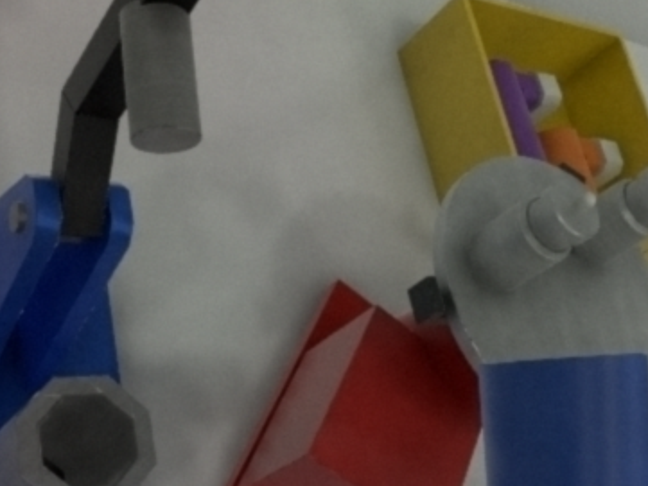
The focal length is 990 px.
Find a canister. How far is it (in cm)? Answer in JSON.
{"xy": [517, 257], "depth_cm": 30.0}
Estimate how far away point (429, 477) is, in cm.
33.6
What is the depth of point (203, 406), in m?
0.361
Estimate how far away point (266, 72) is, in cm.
45.1
